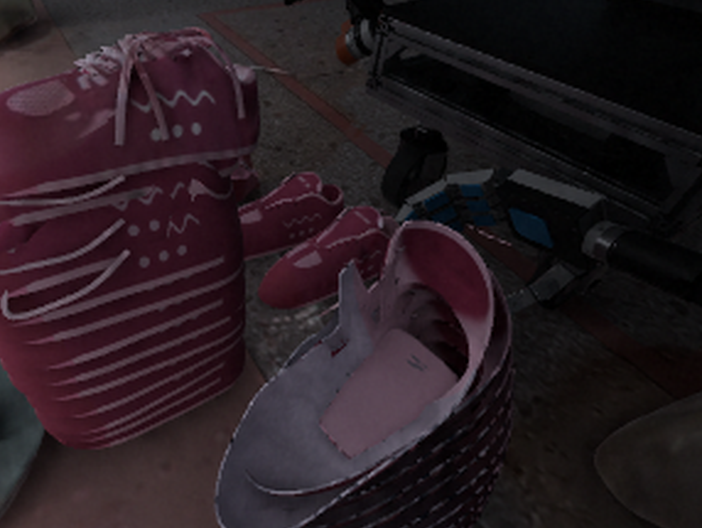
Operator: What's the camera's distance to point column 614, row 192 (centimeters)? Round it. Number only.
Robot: 69
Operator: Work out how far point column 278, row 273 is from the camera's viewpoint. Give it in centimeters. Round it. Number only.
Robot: 78
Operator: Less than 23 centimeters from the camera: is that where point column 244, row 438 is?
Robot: no
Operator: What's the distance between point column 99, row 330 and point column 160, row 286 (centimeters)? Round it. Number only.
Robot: 7
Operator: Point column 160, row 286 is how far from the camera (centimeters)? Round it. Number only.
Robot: 43
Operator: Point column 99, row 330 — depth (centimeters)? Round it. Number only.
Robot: 39
